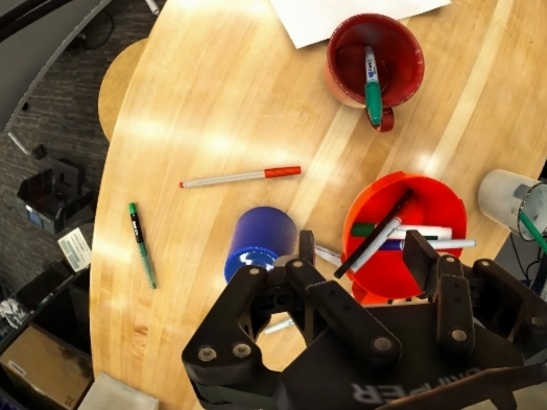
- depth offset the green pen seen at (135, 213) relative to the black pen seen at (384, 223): 69 millimetres
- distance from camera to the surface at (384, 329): 69 millimetres
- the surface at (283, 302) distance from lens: 114 millimetres
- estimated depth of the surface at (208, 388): 66 millimetres
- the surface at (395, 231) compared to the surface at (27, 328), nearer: The surface at (395, 231)
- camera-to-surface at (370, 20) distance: 194 millimetres
